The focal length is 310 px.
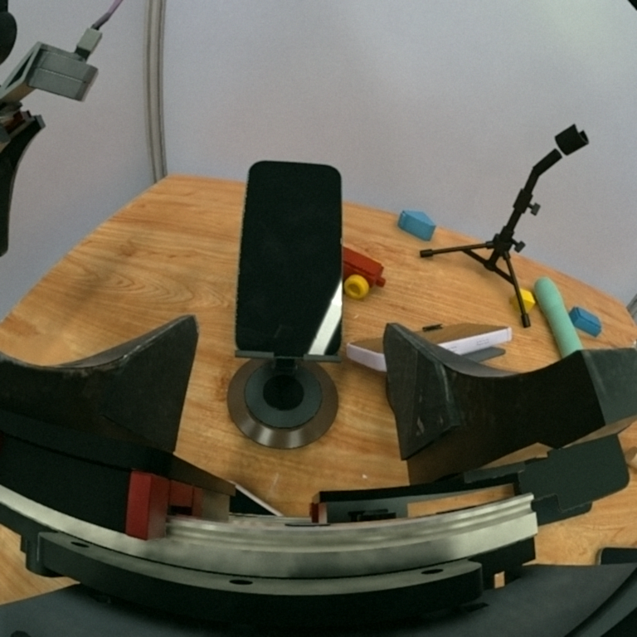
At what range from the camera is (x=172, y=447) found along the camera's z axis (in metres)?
0.11

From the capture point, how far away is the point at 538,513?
0.637 ft

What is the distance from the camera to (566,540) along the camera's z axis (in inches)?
6.99

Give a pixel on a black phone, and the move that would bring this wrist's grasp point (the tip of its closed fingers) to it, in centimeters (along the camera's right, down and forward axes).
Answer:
(289, 307), offset (-0.4, -0.5, 6.0)

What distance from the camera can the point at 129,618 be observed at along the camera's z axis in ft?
0.05

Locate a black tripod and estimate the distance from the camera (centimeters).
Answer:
[507, 232], 37.6 centimeters

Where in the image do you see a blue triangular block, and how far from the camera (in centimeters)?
[419, 226], 48.1 centimeters

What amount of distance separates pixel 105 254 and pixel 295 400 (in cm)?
33.8

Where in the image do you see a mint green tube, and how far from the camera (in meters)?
[561, 325], 0.353 meters

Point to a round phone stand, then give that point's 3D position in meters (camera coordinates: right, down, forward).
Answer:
[301, 414], at (-0.014, 0.077, 0.243)

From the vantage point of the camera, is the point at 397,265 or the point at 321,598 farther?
the point at 397,265

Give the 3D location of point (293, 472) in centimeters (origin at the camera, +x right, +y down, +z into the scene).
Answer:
(-1.9, 11.7, 21.8)

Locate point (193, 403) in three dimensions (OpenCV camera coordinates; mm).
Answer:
(-105, 72, 244)

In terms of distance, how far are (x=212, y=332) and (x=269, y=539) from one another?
11.39 inches

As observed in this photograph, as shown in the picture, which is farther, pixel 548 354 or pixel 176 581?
pixel 548 354

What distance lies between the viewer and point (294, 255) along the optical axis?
0.683 ft

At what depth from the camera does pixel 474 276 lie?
1.454 feet

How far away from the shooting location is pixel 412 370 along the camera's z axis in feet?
0.36

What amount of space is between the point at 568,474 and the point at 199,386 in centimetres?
31.6

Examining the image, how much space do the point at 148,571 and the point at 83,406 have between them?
5.9cm

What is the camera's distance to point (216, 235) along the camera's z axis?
419 millimetres

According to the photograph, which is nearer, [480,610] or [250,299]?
[480,610]
